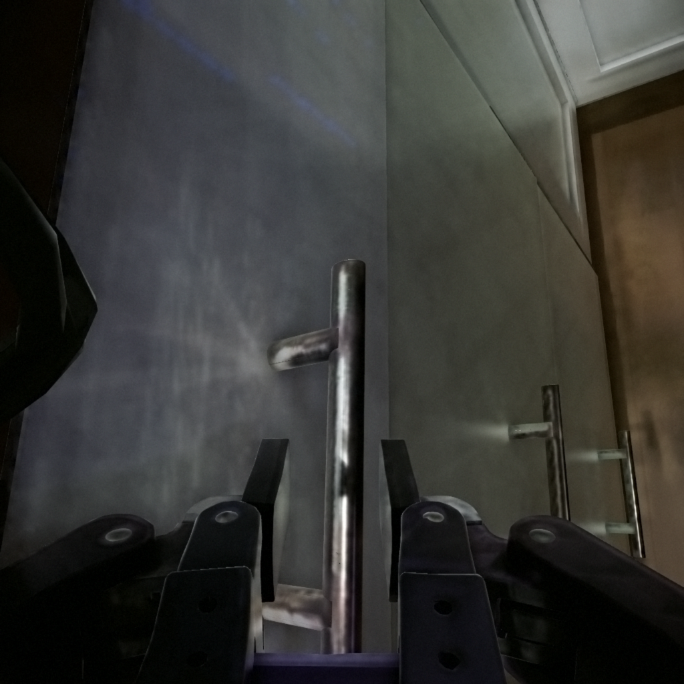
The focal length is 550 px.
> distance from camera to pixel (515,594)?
9.2 centimeters
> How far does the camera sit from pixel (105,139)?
14.2 centimeters
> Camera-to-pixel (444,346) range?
30.0 centimeters
